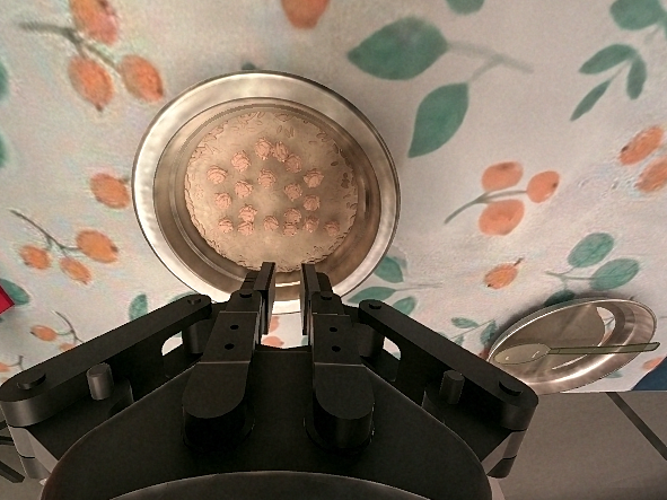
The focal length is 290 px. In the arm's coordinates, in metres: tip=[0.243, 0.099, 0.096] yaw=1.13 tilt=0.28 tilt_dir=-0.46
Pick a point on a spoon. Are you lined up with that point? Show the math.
Spoon: pixel (521, 354)
Going straight down, the gripper lands at: (289, 243)
Offset right in the picture ≈ 0.225 m
Offset up in the picture ≈ -0.123 m
Picture right, in the arm's axes = (cos(yaw), sin(yaw)) = (cos(1.13), sin(1.13)) = (0.427, 0.904)
Picture up, in the arm's axes = (-sin(yaw), cos(yaw)) = (-0.904, 0.427)
Move = offset right × picture right + offset up × picture up = 0.225 × (0.427, 0.904) + (-0.123) × (-0.904, 0.427) = (0.207, 0.151) m
Goal = tip + move = (0.243, 0.099) + (0.207, 0.151) = (0.450, 0.250) m
Length of the move = √(0.207² + 0.151²) = 0.256 m
Lined up (within 0.02 m)? 0.256 ≥ 0.02, so no
